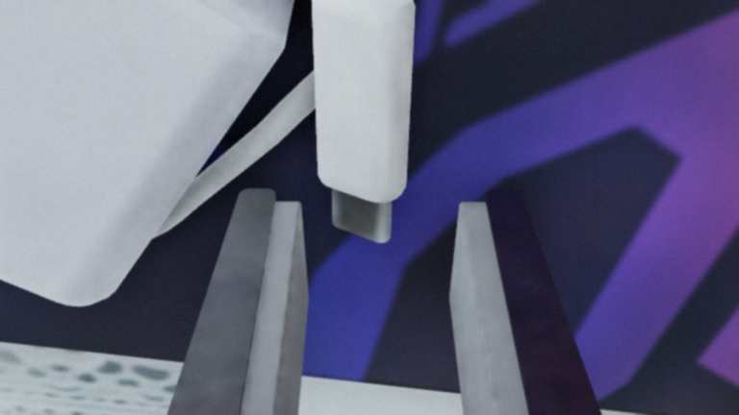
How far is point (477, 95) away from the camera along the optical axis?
0.108 meters

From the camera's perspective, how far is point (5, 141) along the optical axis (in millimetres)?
80

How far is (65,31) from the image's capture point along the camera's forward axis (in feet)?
0.234

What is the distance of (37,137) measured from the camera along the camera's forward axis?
0.080 meters

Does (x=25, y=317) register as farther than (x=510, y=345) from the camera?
Yes

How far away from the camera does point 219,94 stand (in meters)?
0.077

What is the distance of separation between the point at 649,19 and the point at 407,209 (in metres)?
0.049

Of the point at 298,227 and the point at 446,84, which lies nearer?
the point at 298,227

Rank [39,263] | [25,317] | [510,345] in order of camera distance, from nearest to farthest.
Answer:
[510,345] → [39,263] → [25,317]

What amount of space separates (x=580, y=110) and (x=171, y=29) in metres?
0.067

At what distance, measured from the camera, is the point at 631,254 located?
130 mm

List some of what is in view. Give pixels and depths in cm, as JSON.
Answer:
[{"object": "white charging cable", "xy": [267, 138], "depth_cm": 9.5}]

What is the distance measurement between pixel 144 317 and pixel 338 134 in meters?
0.082

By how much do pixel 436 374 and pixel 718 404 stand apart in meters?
0.068

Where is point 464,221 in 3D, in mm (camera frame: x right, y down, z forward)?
(11, 2, 80)

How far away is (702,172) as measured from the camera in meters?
0.118

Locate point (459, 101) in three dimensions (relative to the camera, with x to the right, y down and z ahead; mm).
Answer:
(14, -17, 109)

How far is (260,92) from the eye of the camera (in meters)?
0.108
